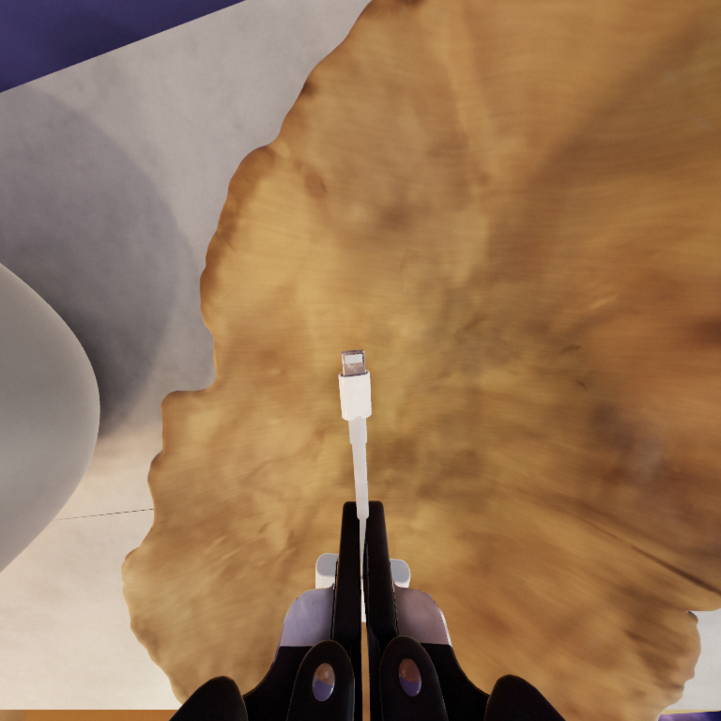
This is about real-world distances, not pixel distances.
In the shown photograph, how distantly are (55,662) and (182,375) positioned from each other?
1.075ft

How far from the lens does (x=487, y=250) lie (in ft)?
0.231

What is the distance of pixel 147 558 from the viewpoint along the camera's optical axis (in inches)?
3.39

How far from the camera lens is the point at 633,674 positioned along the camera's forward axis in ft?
0.296

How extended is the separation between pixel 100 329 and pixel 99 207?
6.1 cm

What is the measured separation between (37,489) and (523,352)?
192mm

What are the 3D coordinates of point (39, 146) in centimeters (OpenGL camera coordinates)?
(-14.7, 9.8, -9.7)

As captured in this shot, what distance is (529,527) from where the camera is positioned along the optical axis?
10.4cm

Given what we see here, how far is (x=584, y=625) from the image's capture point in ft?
0.315

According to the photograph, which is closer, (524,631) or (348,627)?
(348,627)

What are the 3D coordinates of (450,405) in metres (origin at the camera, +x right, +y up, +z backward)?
(0.043, -0.021, -0.102)

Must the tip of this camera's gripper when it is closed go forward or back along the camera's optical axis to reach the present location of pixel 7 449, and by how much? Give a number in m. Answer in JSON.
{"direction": "back", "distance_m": 0.019}

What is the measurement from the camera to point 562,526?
3.82 inches

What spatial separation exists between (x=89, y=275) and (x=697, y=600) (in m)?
0.296

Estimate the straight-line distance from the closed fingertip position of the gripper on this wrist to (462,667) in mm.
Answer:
110

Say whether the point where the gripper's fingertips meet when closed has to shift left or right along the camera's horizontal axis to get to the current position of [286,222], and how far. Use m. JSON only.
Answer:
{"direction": "left", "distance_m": 0.021}

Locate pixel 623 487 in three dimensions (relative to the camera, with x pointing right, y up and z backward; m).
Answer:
(0.108, -0.052, -0.087)

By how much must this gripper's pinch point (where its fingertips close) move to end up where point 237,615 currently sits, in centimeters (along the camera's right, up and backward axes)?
(-6.5, -6.9, -2.4)

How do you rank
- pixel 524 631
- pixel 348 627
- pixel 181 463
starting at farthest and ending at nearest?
pixel 524 631 > pixel 181 463 > pixel 348 627

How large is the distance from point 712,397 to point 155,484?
0.649ft

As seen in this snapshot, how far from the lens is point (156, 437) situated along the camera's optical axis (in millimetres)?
130

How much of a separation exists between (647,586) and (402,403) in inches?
4.65

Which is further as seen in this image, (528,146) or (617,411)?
(617,411)

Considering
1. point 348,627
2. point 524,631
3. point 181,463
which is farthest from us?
point 524,631

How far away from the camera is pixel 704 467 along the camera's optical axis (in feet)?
0.262

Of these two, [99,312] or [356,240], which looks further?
[99,312]

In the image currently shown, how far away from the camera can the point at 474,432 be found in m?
0.105
